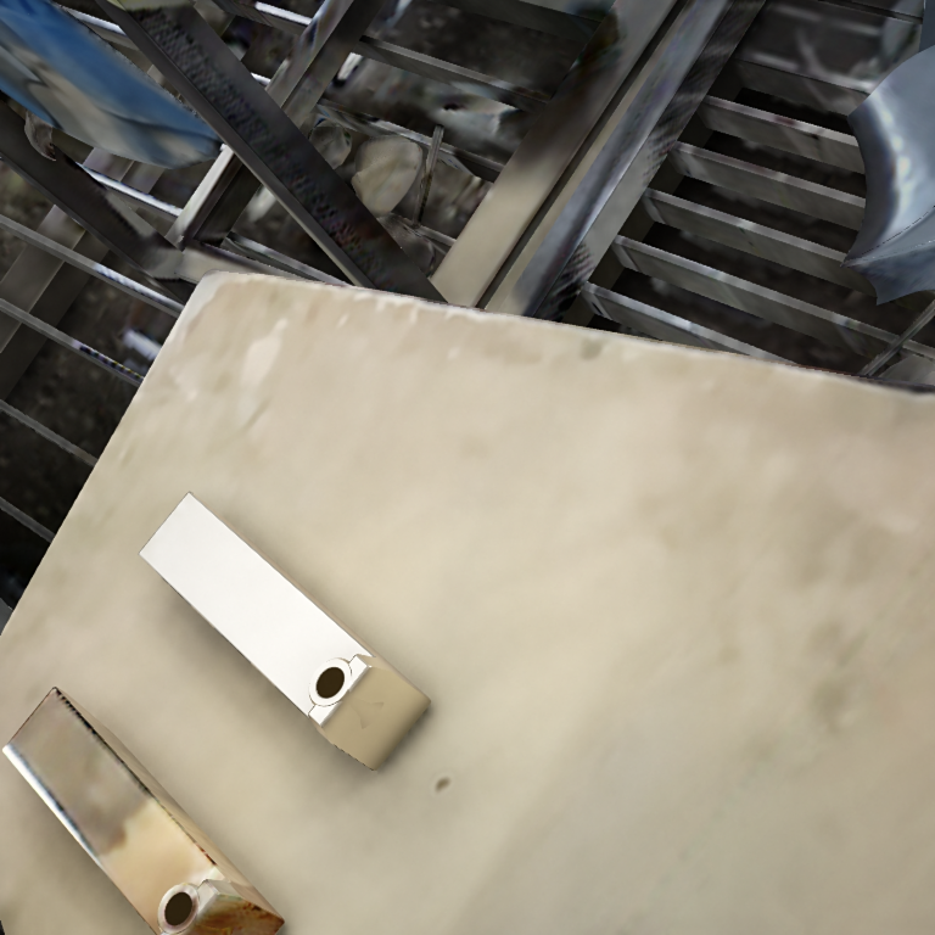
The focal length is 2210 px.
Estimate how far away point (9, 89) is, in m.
1.142
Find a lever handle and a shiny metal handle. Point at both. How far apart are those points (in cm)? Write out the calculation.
Lever handle: at (348, 707), depth ≈ 62.9 cm
Shiny metal handle: at (144, 828), depth ≈ 66.1 cm
Offset in the image plane ≈ 7.4 cm
Depth offset = 66.1 - 62.9 = 3.2 cm
Straight-line distance = sqrt(offset in the image plane^2 + depth offset^2) = sqrt(7.4^2 + 3.2^2) = 8.1 cm
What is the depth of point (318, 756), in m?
0.664
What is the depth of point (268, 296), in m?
0.775
